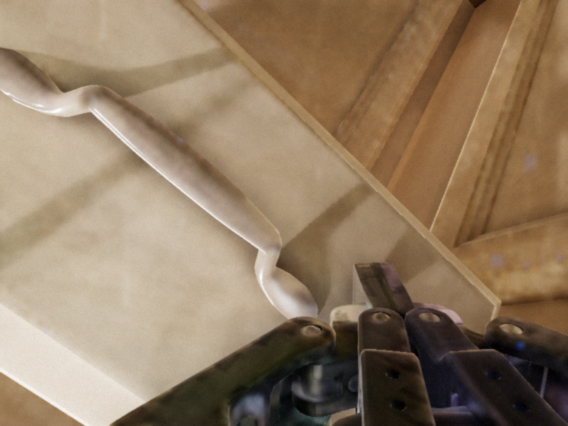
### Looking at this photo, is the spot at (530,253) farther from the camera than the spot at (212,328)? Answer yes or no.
yes

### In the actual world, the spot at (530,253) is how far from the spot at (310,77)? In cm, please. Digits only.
30.4

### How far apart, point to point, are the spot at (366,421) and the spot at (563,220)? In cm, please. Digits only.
23.6

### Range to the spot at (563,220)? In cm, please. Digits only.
26.4

